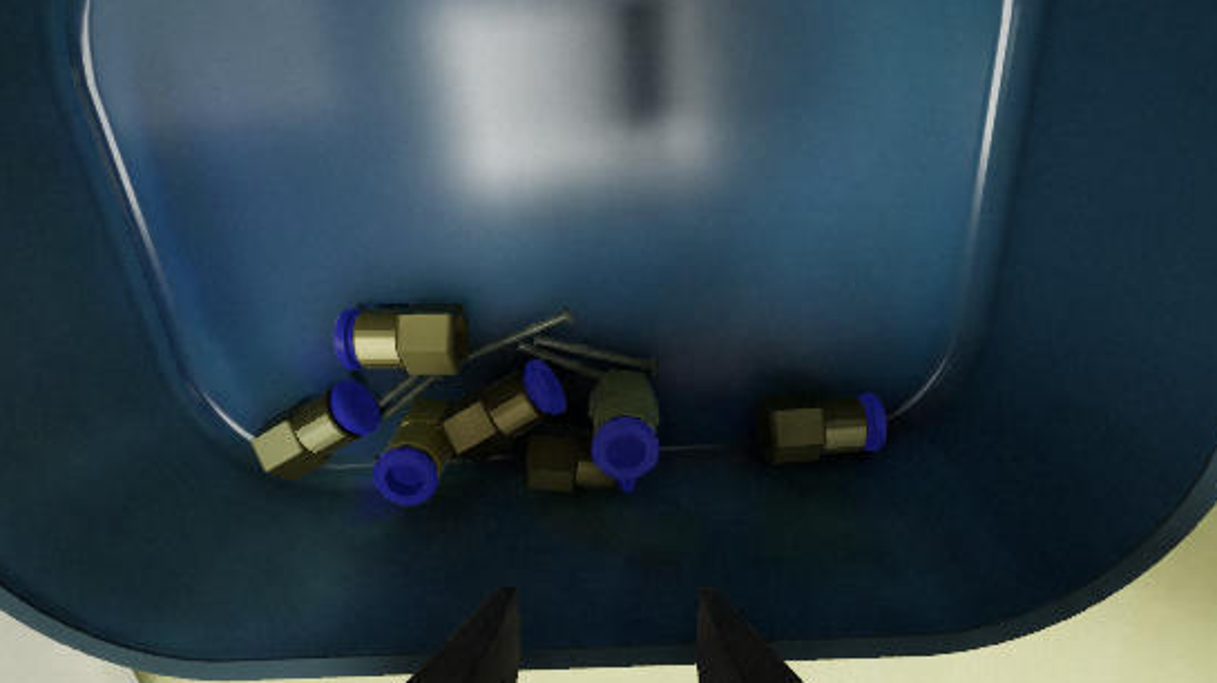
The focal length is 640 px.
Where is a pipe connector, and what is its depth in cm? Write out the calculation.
Pixel: (615, 422)
Edges: (594, 425), (658, 422)
Size in pixels = √((658 - 594)² + (425 - 422)²) = 64 px
Real size ≈ 1.5 cm
Depth = focal length × real size / size in pixels = 640 × 1.5 / 64 = 15.0 cm
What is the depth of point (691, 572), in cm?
14.7
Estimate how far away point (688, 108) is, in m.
0.15
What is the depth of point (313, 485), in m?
0.18
